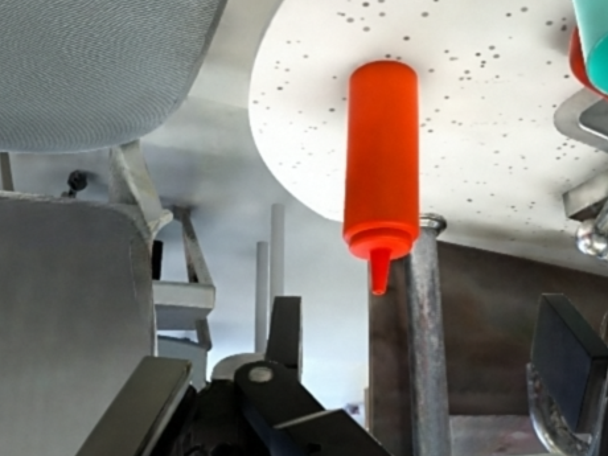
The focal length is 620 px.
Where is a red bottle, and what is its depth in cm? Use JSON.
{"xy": [376, 179], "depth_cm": 26.3}
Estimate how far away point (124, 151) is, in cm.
54.1
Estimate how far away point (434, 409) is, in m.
0.41
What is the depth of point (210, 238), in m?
1.90
